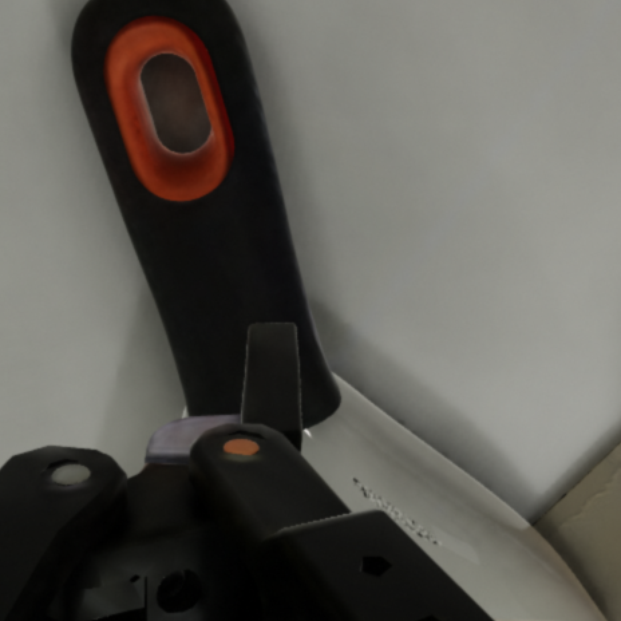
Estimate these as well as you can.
I need to know which is nearer the camera, the spot at column 272, row 171 or the spot at column 478, row 396.
(a) the spot at column 478, row 396
(b) the spot at column 272, row 171
b
Which of the spot at column 531, row 406 or the spot at column 196, row 352 is the shorter distance from the camera?
(a) the spot at column 531, row 406
(b) the spot at column 196, row 352
b
What depth does the camera see the spot at column 439, row 201 at?
(a) 15.9 cm
(b) 25.4 cm
b
At what distance from the camera does the spot at column 458, row 280 appear?
(a) 26.2 cm
(b) 12.1 cm
(c) 56.6 cm
(d) 122.4 cm
a
Estimate how far from the lens the spot at column 109, row 273 is.
(a) 25.8 cm
(b) 18.0 cm
a
